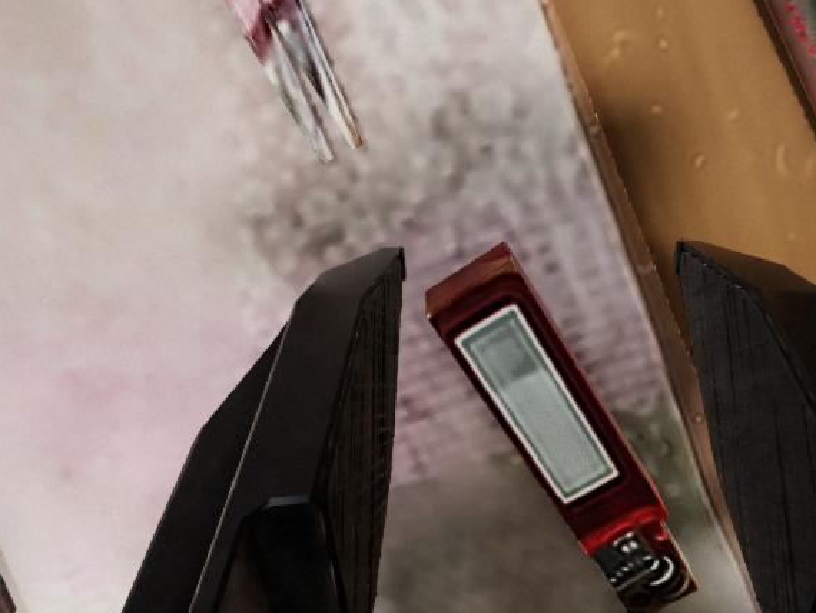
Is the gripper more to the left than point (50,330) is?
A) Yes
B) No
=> B)
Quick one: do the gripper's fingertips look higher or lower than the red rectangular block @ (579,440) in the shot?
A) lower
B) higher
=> B)
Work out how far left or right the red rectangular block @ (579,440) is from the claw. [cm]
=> 1.0 cm right.
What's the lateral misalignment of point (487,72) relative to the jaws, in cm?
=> 0.9 cm left.
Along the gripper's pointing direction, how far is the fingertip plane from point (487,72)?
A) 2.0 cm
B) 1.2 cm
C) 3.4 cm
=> C)
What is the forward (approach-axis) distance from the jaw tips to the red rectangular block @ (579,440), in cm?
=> 1.0 cm.
